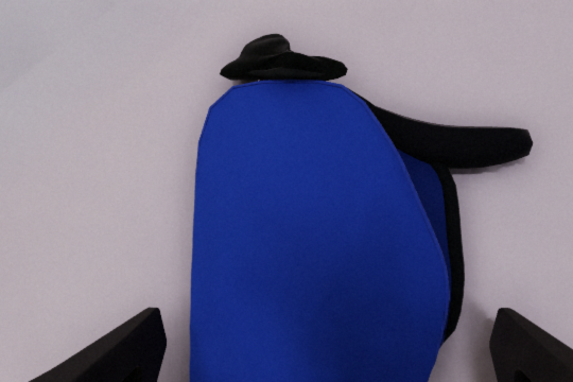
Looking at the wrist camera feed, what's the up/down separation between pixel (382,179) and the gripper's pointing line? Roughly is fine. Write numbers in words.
Up: three centimetres
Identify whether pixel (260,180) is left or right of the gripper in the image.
Left
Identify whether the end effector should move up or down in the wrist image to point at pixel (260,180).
Up
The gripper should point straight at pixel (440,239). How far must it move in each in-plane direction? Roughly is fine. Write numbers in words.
Right: four centimetres, up: one centimetre
